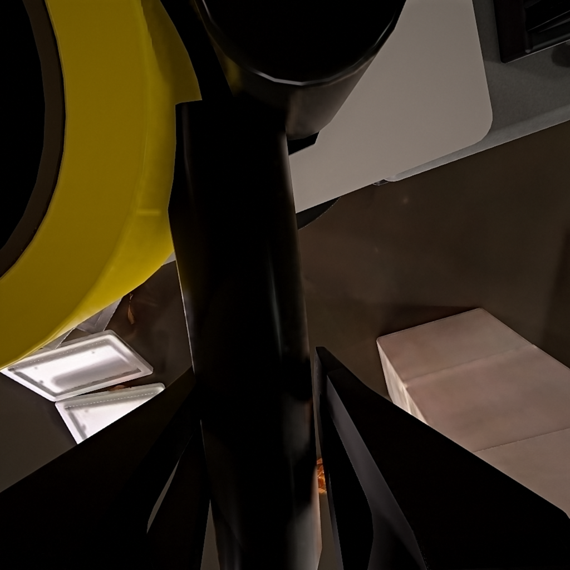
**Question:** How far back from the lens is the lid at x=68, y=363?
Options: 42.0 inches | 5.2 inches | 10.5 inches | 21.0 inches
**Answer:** 42.0 inches

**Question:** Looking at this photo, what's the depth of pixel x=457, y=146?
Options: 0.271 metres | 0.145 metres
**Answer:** 0.145 metres

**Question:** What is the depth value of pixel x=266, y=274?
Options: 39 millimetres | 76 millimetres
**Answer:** 76 millimetres

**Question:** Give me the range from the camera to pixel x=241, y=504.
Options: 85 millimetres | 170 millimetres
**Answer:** 85 millimetres

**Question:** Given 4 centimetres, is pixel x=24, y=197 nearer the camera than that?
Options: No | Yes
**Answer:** No

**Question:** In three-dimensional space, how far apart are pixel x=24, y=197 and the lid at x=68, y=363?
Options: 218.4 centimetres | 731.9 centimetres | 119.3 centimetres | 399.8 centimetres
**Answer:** 119.3 centimetres

